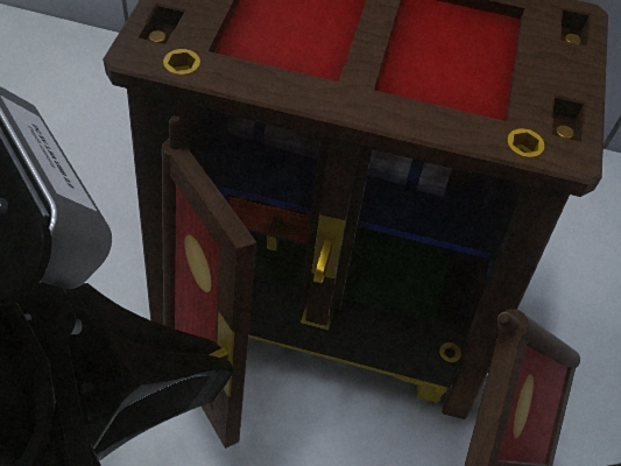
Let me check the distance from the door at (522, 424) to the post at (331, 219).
119mm.
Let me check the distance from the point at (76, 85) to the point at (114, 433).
387mm.
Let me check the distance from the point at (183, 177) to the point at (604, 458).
319mm.
